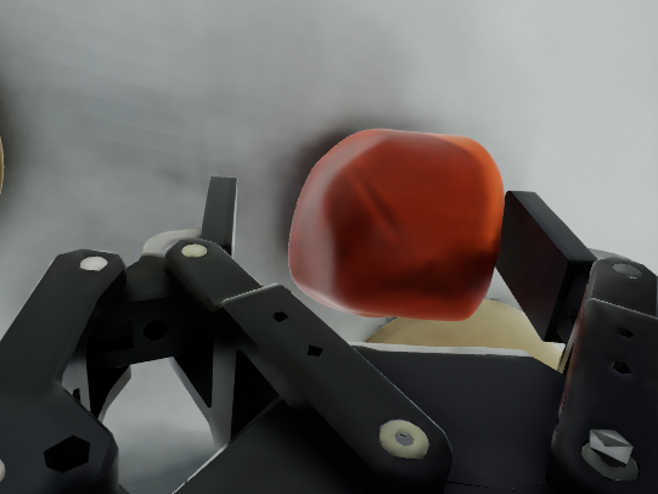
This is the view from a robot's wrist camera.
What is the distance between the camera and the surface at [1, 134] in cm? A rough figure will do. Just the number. 15
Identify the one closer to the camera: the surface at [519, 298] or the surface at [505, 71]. surface at [519, 298]
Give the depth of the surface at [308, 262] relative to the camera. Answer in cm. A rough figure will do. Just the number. 17
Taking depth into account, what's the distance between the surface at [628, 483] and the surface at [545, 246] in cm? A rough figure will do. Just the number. 8
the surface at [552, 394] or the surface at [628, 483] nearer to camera surface at [628, 483]
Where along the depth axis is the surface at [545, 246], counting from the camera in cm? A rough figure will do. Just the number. 14
